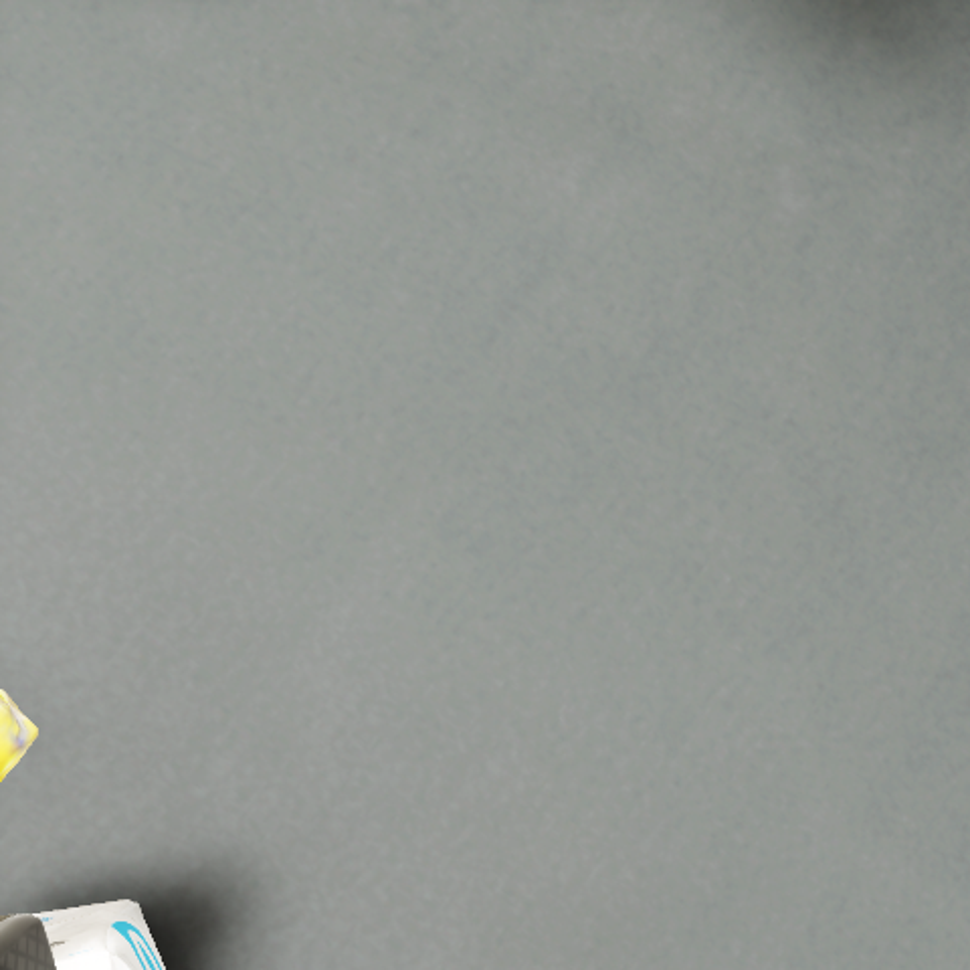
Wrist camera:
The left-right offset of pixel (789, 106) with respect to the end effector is 2.4cm right.
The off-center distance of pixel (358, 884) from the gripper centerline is 4.6cm left.
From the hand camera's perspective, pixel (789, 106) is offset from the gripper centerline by 5.8cm up.
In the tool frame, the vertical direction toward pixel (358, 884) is down.
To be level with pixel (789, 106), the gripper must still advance 16.1cm.
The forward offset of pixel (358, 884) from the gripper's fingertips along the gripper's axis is 9.6cm.
